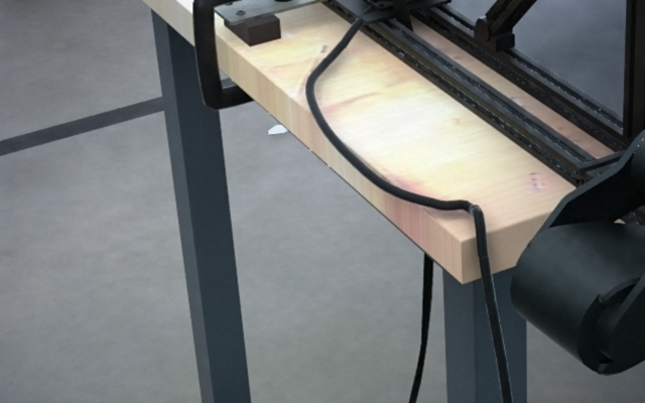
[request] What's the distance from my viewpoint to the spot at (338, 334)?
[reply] Approx. 8.4 ft.
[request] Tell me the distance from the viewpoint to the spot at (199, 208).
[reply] Approx. 6.3 ft.
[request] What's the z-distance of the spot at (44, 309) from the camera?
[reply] Approx. 8.7 ft.
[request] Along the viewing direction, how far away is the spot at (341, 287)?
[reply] Approx. 8.7 ft.
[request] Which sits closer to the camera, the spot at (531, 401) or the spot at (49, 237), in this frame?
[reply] The spot at (531, 401).
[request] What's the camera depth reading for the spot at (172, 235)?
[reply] Approx. 9.3 ft.
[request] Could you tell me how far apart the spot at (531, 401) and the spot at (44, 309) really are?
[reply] Approx. 2.7 ft.
